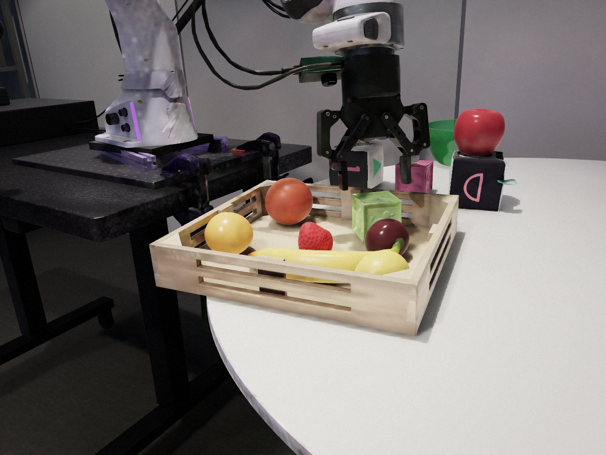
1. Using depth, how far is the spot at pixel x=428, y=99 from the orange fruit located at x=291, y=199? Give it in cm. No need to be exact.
113 cm.
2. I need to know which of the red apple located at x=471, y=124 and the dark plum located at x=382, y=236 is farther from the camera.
The red apple.
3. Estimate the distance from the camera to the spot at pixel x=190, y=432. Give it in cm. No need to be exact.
136 cm.
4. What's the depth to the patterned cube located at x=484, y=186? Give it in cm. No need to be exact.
75 cm.
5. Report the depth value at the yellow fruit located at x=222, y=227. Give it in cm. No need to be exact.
60 cm.
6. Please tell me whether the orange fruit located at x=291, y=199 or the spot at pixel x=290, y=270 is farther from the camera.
The orange fruit located at x=291, y=199.
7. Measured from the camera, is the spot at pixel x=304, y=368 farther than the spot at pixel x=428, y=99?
No.
